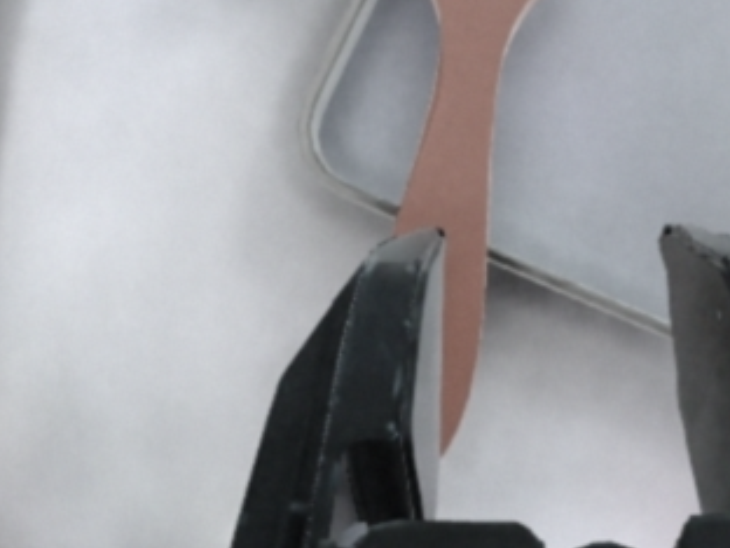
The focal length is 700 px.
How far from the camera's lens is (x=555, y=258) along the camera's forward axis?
17.1 centimetres

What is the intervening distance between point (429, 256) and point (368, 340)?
0.070 ft

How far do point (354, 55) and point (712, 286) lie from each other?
0.384 feet

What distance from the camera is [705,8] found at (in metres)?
0.162

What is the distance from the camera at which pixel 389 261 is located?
81mm

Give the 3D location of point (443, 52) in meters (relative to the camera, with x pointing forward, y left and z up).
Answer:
(0.137, -0.015, 0.045)

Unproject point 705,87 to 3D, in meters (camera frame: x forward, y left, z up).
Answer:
(0.164, -0.088, 0.049)

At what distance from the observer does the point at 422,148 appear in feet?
0.455

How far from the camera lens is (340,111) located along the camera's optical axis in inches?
6.70

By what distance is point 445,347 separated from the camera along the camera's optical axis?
0.140 metres

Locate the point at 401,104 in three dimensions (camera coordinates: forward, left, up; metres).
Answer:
(0.169, -0.008, 0.041)

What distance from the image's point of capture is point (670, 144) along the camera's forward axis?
0.166 m

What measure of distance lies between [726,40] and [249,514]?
169 mm

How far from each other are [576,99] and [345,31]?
6.1cm

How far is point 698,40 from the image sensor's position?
0.163m

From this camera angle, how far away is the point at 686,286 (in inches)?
3.45
